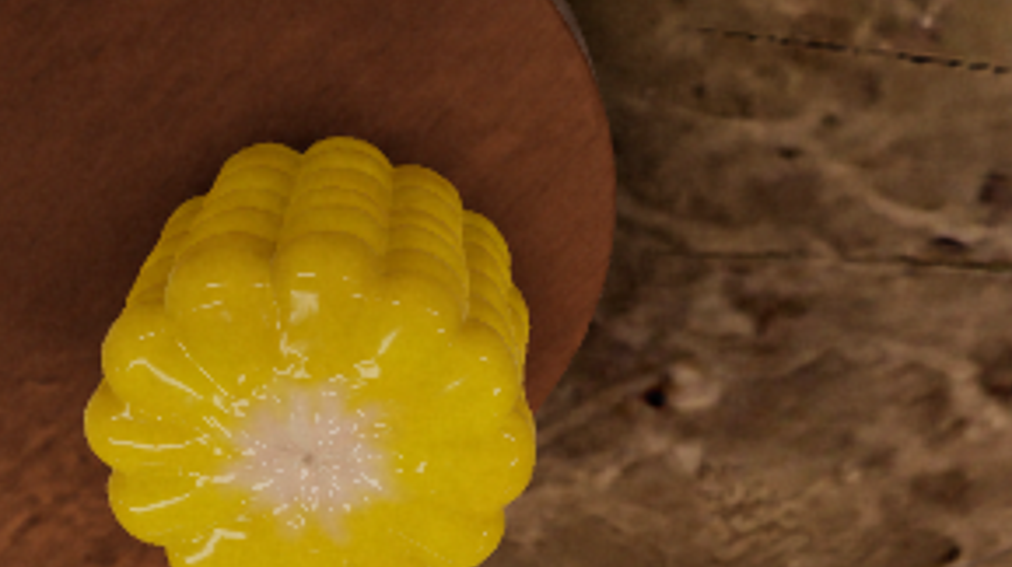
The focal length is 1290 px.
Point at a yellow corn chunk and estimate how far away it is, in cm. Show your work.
Pixel: (313, 292)
Opposite edges: (98, 386), (521, 364)
Size in pixels = √((521 - 98)² + (386 - 364)²) = 424 px
True size ≈ 4.2 cm
Depth = focal length × true size / size in pixels = 1290 × 4.2 / 424 = 12.8 cm
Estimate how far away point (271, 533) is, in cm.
13.2
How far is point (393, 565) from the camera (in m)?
0.134
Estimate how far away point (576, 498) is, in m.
0.193
